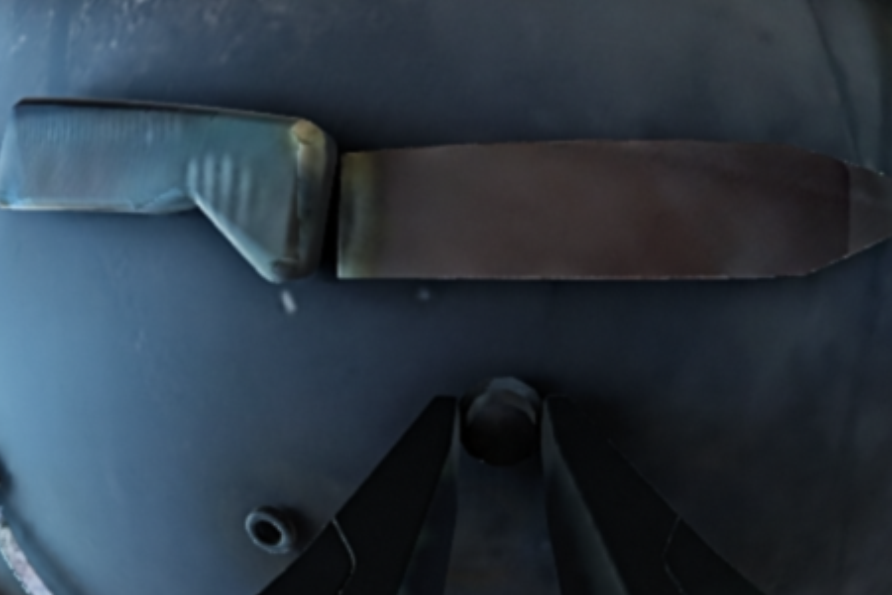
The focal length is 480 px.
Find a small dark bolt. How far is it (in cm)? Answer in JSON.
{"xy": [508, 421], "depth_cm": 7.6}
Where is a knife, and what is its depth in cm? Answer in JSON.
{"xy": [617, 213], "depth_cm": 8.1}
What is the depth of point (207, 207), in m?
0.070
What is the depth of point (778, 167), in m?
0.080
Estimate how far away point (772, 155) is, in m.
0.079
